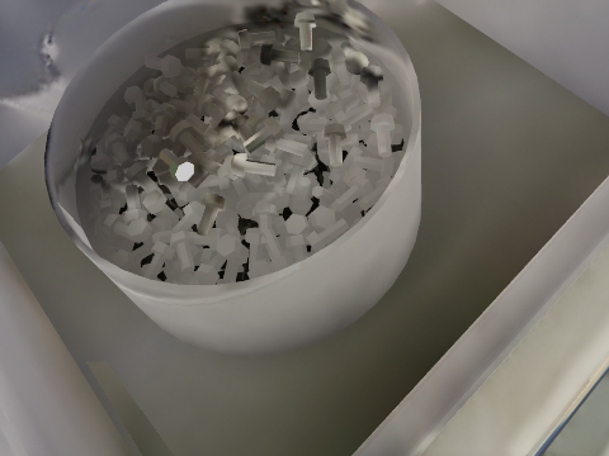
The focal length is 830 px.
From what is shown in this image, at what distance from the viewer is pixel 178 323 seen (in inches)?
8.18

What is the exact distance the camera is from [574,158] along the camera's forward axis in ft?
0.76

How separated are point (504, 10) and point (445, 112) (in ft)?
0.12

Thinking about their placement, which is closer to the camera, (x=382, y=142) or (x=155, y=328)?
(x=382, y=142)

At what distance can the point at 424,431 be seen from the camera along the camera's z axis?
0.14 m

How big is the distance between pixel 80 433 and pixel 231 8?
0.12 meters

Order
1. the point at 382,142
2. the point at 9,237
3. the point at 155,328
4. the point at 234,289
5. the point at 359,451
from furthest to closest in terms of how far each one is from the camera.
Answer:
the point at 9,237
the point at 155,328
the point at 382,142
the point at 234,289
the point at 359,451

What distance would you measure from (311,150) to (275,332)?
0.06 metres

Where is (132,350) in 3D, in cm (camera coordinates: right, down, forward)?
(-4.7, 3.3, 22.8)

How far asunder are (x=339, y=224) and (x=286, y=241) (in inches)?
0.54

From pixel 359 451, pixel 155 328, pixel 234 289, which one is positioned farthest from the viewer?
pixel 155 328

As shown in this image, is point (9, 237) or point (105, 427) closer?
point (105, 427)

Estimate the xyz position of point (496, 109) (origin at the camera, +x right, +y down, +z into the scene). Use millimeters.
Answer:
(57, -35, 246)

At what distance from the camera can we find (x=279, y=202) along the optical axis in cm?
20.7

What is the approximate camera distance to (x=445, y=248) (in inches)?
8.90

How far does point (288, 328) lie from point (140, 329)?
48mm

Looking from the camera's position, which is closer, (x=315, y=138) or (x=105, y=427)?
(x=105, y=427)

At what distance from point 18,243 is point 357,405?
0.381ft

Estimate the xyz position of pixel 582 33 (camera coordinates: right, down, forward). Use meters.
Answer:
(0.077, -0.054, 0.228)

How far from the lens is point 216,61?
0.772ft

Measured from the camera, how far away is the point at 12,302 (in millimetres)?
216

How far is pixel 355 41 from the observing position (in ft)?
0.75

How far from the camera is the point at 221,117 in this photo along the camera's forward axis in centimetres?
21.7
